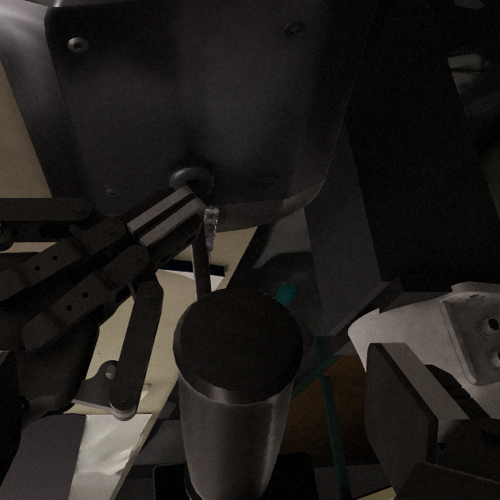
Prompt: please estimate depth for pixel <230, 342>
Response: 6.5 inches

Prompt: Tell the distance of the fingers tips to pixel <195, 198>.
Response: 7.6 inches

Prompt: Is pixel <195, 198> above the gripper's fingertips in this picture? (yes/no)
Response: yes

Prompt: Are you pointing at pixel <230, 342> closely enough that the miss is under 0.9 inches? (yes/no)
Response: yes

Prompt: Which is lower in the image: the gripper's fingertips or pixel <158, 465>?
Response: pixel <158, 465>

